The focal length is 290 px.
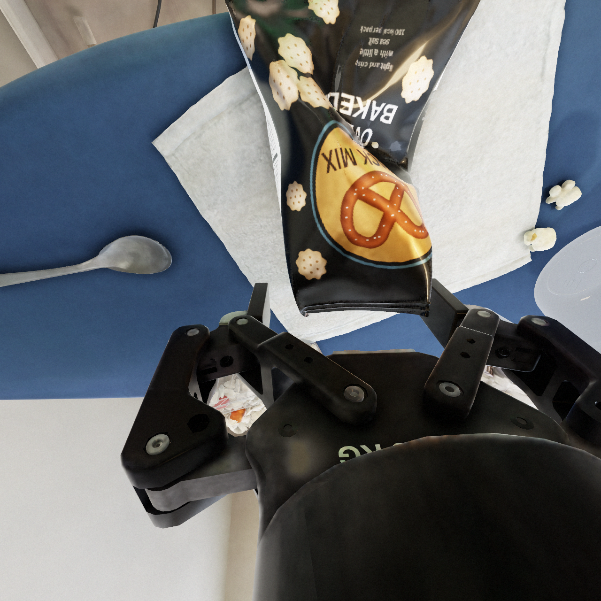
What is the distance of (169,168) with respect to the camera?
0.188 meters

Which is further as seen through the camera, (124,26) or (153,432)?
(124,26)

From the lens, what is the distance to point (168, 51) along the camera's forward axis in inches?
6.03

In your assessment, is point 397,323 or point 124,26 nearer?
point 397,323

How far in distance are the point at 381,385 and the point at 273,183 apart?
0.157 m

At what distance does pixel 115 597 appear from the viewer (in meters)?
0.689

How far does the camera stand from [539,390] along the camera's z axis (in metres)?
0.111

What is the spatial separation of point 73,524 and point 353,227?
88.0cm

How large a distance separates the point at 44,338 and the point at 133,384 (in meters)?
0.100

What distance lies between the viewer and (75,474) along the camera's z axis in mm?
647

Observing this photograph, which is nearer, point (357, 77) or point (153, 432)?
point (153, 432)

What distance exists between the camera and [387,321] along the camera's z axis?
30.1 cm

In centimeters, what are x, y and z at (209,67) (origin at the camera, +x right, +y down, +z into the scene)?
(-5.0, -12.8, 15.8)

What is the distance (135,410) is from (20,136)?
890mm

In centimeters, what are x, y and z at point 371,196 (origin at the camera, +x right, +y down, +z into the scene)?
(3.0, -4.5, 12.3)

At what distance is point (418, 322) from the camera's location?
30.7 cm

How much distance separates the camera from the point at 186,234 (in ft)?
0.717
